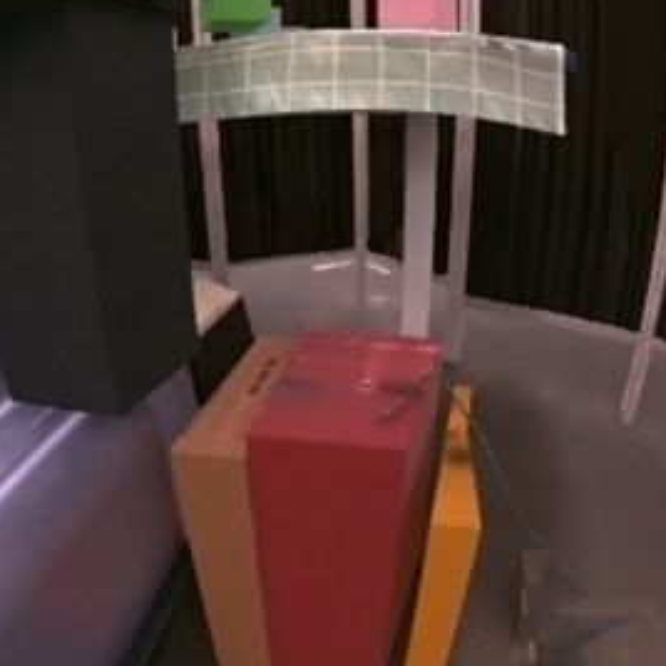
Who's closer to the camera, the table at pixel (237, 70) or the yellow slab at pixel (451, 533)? Going with the yellow slab.
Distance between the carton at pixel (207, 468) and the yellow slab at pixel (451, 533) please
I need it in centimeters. About 21.7 centimetres, straight-line.
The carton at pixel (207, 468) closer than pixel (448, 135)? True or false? True
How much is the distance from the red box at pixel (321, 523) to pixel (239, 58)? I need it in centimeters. Approximately 49.8 centimetres.
